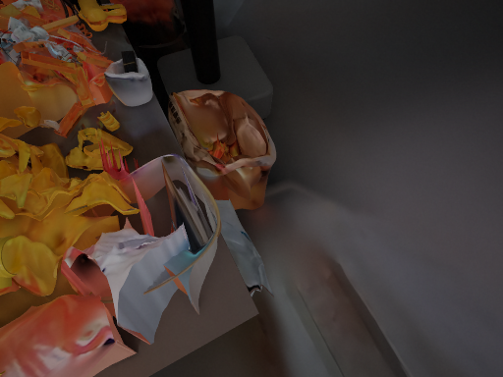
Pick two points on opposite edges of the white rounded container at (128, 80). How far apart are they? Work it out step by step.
True span: about 13.5 cm
Edges: (120, 59), (138, 104)
Span in pixels = sqrt((138 - 120)^2 + (104 - 59)^2) = 48 px
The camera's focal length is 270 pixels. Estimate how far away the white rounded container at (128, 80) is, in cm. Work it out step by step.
Distance from the camera = focal length * true span / span in pixels = 270 * 13.5 / 48 = 75.9 cm
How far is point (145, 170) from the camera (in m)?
0.61
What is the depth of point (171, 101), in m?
0.98
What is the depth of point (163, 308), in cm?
56.3
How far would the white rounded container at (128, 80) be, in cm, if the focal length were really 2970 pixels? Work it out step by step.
Distance from the camera = focal length * true span / span in pixels = 2970 * 13.5 / 48 = 835.3 cm
